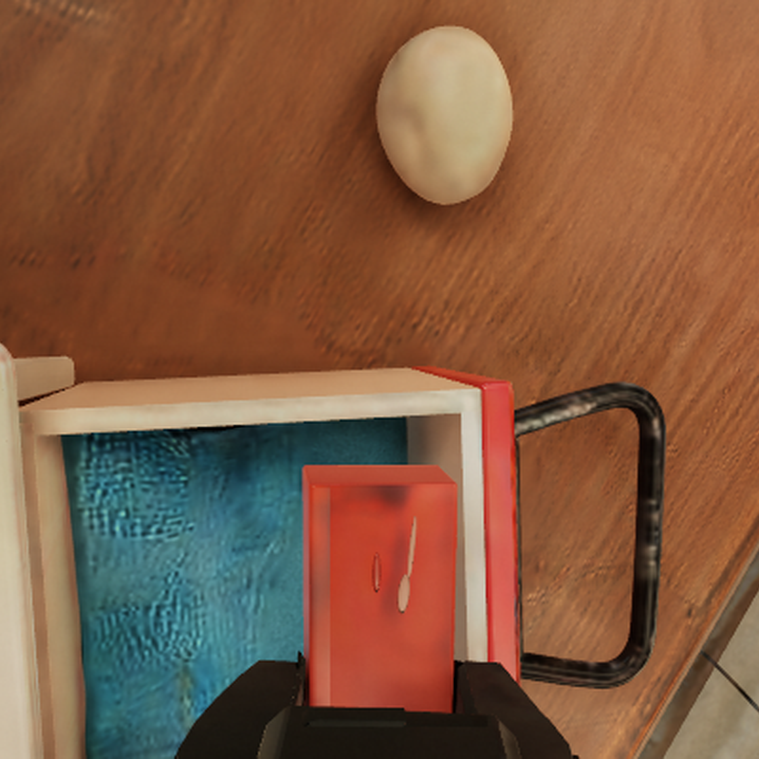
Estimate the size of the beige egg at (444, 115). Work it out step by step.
Physical size ~ 5.5 cm
Opposite edges: (444, 26), (444, 204)
Size in the image = 204 - 26 = 178 px
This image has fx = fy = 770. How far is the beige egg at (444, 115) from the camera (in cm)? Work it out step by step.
Depth = focal length * physical size / size in the image = 770 * 5.5 / 178 = 23.8 cm
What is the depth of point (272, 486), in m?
0.22
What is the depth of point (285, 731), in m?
0.08
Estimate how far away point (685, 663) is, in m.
0.30
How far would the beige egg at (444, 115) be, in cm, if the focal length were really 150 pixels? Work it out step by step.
Depth = focal length * physical size / size in the image = 150 * 5.5 / 178 = 4.6 cm
